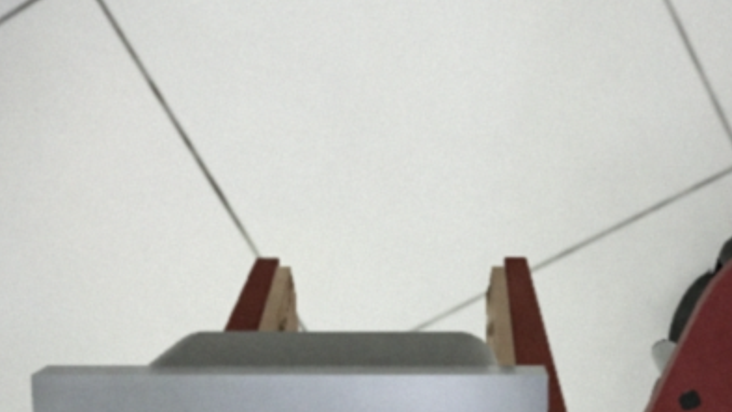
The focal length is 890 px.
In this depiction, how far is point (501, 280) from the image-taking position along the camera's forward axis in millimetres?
131

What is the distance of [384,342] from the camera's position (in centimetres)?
6.0

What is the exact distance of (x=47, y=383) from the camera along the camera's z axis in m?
0.048

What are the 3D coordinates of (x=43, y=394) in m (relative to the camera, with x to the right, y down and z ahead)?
(-0.017, 0.010, 0.048)

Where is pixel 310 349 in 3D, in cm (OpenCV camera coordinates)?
(-0.4, 0.9, 5.8)

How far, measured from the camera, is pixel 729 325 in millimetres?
502

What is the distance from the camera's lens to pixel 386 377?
0.151ft

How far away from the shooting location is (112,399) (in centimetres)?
4.7

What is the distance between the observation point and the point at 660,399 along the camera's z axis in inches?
20.38

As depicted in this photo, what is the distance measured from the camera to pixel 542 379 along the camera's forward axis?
0.045m

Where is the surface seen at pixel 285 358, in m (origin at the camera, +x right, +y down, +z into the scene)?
(-0.005, 0.010, 0.056)

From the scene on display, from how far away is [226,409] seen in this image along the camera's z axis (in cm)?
4.7
